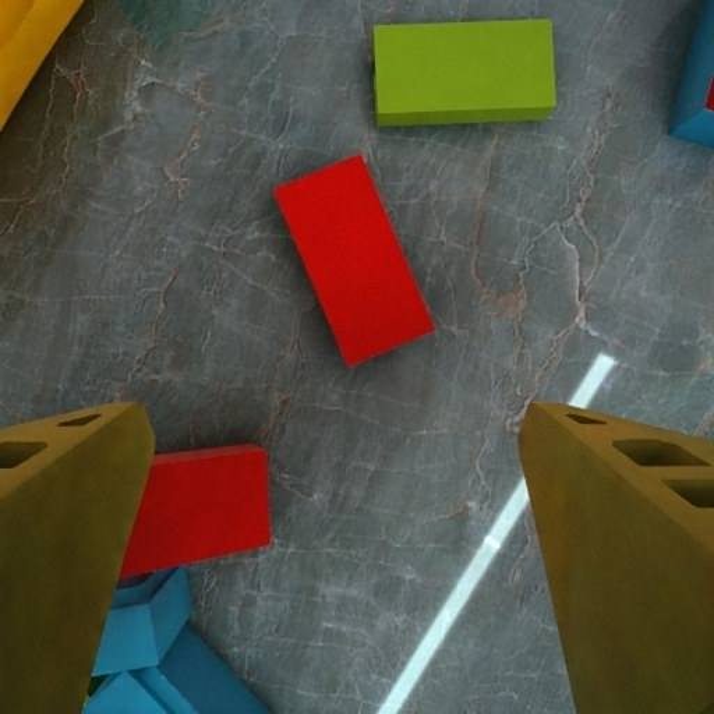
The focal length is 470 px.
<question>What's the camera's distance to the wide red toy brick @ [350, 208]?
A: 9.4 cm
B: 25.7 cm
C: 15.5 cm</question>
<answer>C</answer>
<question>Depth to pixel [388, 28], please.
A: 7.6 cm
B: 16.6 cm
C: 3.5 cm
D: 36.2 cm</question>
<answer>B</answer>
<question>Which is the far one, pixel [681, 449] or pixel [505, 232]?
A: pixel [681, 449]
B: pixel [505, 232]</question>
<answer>B</answer>
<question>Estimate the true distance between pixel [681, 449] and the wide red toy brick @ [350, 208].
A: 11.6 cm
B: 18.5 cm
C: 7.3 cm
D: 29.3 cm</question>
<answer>A</answer>
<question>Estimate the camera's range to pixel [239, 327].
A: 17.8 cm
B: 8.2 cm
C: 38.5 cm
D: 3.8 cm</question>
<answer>A</answer>
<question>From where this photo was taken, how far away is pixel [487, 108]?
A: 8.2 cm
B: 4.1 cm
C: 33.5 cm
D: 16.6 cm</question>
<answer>D</answer>
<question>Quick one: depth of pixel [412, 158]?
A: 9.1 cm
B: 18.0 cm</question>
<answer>B</answer>
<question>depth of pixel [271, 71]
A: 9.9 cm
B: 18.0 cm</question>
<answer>B</answer>
